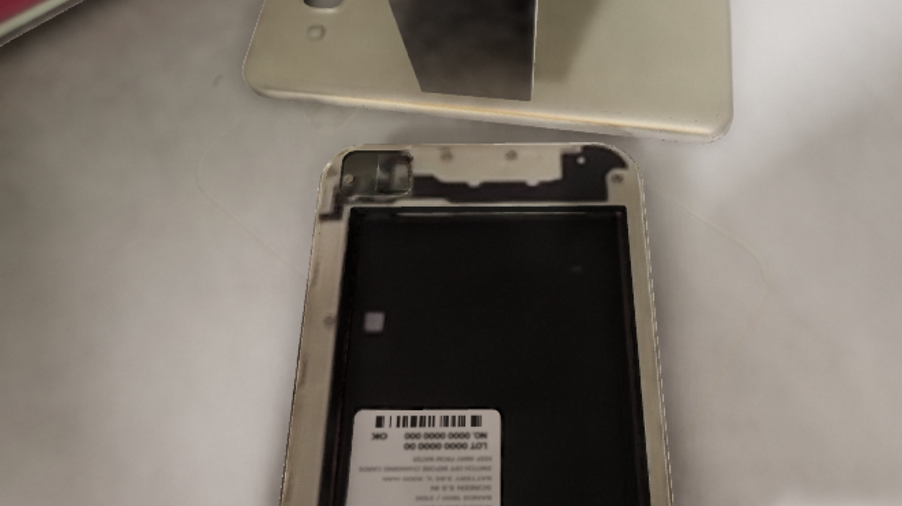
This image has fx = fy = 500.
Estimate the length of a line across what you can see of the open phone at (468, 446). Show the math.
Physical span ≈ 7.7 cm
Opposite edges: (286, 446), (667, 446)
Span in pixels = 667 - 286 = 381 px
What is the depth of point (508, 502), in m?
0.102
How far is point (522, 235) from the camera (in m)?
0.120
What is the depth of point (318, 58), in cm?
15.5
